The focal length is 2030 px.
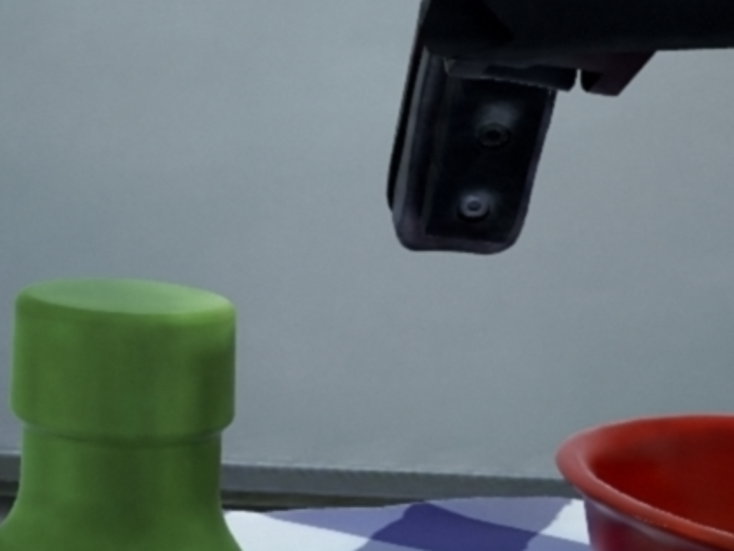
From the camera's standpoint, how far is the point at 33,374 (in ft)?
0.714

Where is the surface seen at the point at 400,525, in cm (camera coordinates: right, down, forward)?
(1.0, 7.5, 61.3)

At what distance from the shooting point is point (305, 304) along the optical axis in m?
1.381

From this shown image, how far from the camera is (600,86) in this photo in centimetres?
28.2

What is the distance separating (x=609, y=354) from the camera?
143.2 cm

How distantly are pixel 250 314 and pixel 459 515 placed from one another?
75.3 cm

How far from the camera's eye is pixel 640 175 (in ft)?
4.650

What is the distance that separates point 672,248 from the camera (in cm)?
143.0

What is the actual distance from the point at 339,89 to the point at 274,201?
87mm

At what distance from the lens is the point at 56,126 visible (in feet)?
4.363

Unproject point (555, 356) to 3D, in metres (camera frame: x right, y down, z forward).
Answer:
(0.132, 0.057, 1.424)

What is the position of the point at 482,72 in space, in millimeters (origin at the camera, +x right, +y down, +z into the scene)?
(16, -28, 281)

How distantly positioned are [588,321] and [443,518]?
81.1cm

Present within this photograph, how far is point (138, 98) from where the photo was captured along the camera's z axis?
1338 mm

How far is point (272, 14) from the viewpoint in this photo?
1.348 metres
